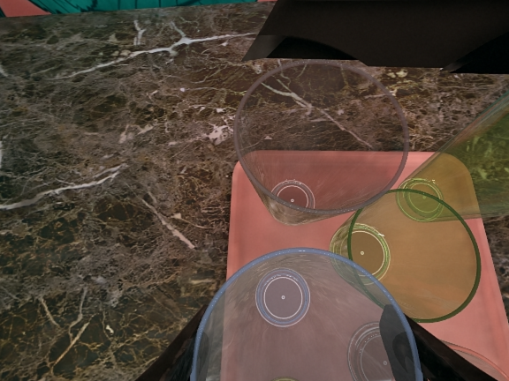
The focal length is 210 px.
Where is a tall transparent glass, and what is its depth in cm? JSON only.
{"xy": [299, 135], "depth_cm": 16.4}
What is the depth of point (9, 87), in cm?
28.1
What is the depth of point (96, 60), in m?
0.293
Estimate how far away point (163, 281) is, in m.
0.219
